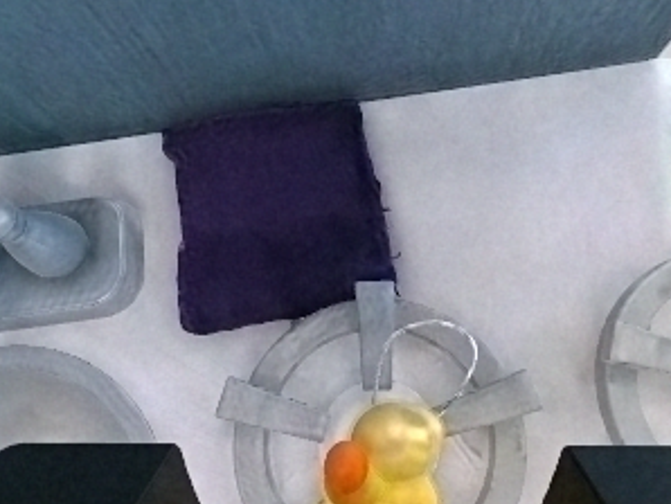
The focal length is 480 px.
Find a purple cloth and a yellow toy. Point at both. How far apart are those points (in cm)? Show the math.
Purple cloth: pixel (271, 169), depth ≈ 24.1 cm
Yellow toy: pixel (350, 482), depth ≈ 13.3 cm
Offset across the image ≈ 12.3 cm
Depth offset = 24.1 - 13.3 = 10.8 cm
Straight-line distance = √(offset across the image² + depth offset²) = √(12.3² + 10.8²) = 16.4 cm
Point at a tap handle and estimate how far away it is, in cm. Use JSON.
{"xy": [39, 235], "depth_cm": 20.1}
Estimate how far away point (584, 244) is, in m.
0.24
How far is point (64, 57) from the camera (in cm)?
20.0
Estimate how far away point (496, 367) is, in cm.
21.7
